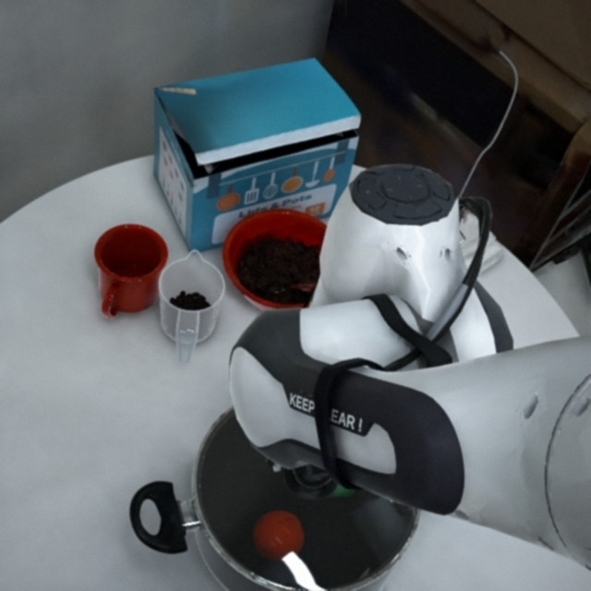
Q1. Does the gap between the lens and the black pot at (162, 499) exceed 0.63m?
A1. Yes

Q2. What's the as-the-crow-flies distance from the black pot at (162, 499) to the red bowl at (263, 222)? Roughly is fine.
A2. 0.5m

Q3. The blue cardboard box at (214, 148) — depth? Roughly is fine.
A3. 1.4m

Q4. What's the range from the camera to the clear measuring cup at (193, 274)? Roughly is fine.
A4. 1.4m

Q5. Give me the range from the camera to the red mug at (124, 251). Roughly is fine.
A5. 1.5m

Q6. The spot at (328, 13) and the spot at (266, 147): which one is nearer to the camera?
A6. The spot at (266, 147)

Q7. camera to the red bowl at (263, 222) distance pls
Roughly is fine.
A7. 1.5m

